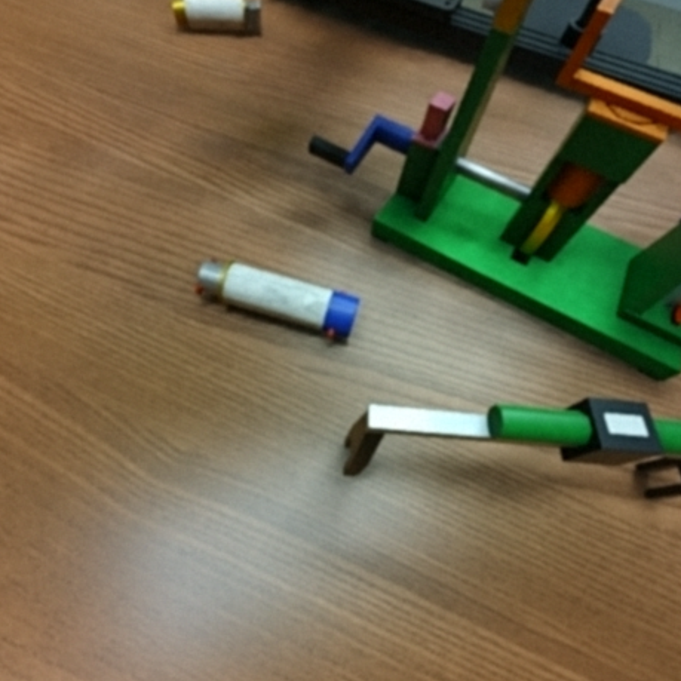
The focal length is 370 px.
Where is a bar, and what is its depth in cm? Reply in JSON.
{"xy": [582, 422], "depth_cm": 15.0}
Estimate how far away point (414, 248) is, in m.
0.30
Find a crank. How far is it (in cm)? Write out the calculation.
Location: (402, 138)
Endpoints: (322, 158), (410, 129)
Span in pixels = √((410 − 322)² + (158 − 129)²) = 93 px
Physical span ≈ 7.3 cm
Distance from the camera = focal length × physical span ÷ span in pixels = 370 × 7.3 ÷ 93 = 29.0 cm
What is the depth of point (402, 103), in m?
0.42
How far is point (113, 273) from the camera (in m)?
0.28
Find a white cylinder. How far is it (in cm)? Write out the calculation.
Location: (209, 6)
Endpoints: (173, 13), (261, 13)
Span in pixels = 261 − 173 = 88 px
Physical span ≈ 10.2 cm
Distance from the camera = focal length × physical span ÷ span in pixels = 370 × 10.2 ÷ 88 = 42.9 cm
